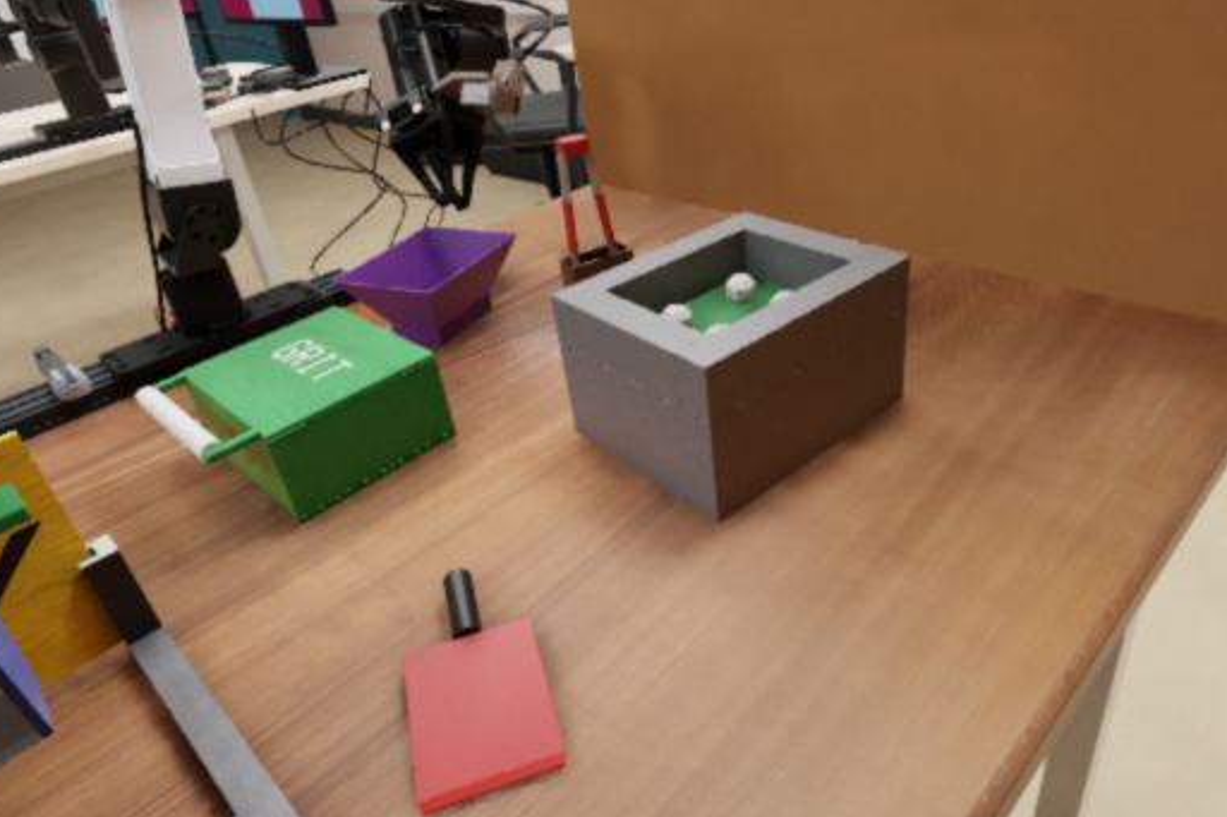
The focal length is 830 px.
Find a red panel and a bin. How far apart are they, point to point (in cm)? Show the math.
Red panel: at (494, 700), depth ≈ 42.1 cm
Bin: at (276, 415), depth ≈ 55.6 cm
Difference in the image plane ≈ 22.0 cm
Depth difference = 55.6 - 42.1 = 13.5 cm
Straight-line distance = √(difference in the image plane² + depth difference²) = √(22.0² + 13.5²) = 25.8 cm
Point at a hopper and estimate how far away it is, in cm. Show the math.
Location: (422, 274)
Edge pixels: (383, 316), (512, 241)
Apparent size = √((512 - 383)² + (316 - 241)²) = 149 px
Physical size ≈ 14.1 cm
Distance from the camera = focal length · physical size / apparent size = 830 · 14.1 / 149 = 78.5 cm
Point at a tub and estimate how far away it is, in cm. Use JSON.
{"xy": [741, 396], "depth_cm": 49.7}
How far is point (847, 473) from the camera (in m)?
0.56
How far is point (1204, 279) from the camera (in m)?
0.67
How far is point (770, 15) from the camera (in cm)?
84.6
